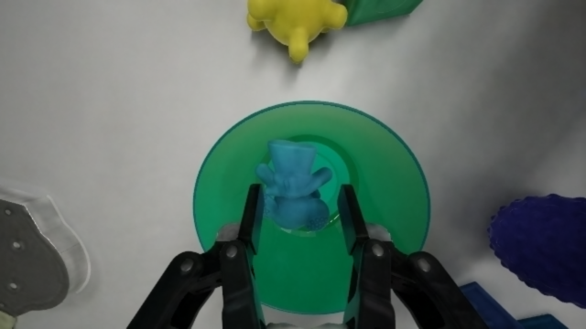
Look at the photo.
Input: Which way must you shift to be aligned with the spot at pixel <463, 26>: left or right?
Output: Right, as far as I can tell.
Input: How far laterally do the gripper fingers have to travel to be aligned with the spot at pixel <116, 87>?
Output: Should be 7.3 in left.
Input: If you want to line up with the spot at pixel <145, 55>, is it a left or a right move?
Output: Left!
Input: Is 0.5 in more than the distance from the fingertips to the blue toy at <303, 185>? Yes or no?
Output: No
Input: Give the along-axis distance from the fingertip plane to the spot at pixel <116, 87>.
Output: 4.3 in.
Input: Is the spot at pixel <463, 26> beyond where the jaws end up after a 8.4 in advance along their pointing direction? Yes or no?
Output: No
